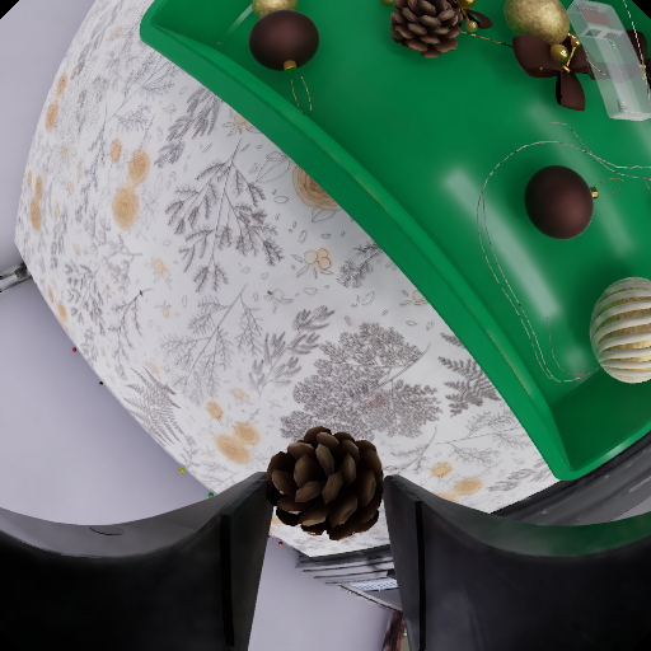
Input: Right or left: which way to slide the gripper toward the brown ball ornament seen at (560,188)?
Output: right
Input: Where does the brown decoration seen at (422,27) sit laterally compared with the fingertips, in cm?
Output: right 4.7
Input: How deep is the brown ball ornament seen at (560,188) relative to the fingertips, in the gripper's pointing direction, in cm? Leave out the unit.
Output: 5.5
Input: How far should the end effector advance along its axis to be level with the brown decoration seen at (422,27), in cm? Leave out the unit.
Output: 8.5
